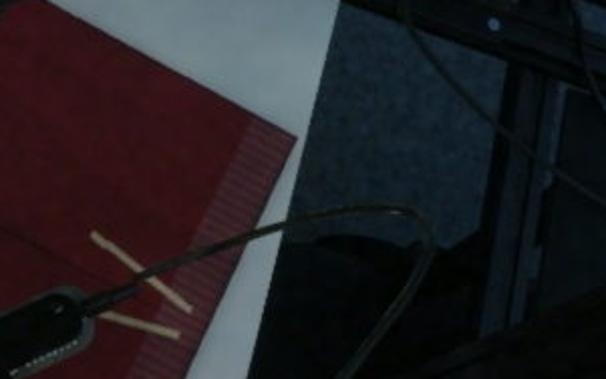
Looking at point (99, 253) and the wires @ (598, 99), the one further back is the wires @ (598, 99).
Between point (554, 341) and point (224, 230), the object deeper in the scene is point (224, 230).
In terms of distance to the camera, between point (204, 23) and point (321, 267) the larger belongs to point (321, 267).
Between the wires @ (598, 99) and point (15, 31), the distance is 41cm.
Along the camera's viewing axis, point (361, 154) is 172cm out.
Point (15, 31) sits 81cm from the camera.
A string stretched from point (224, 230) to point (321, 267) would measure 63cm.
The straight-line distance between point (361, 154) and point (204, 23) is 88cm.
